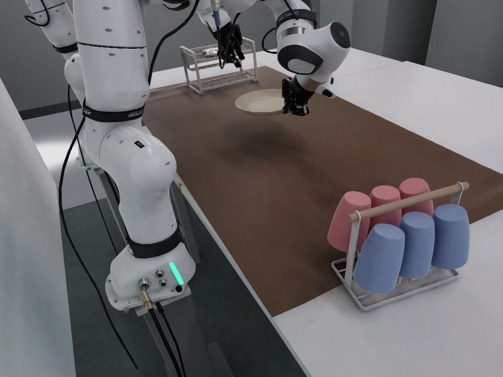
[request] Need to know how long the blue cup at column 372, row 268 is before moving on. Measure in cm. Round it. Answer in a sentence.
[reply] It's 12 cm long.
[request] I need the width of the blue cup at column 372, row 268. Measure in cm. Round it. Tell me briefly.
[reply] About 7 cm across.
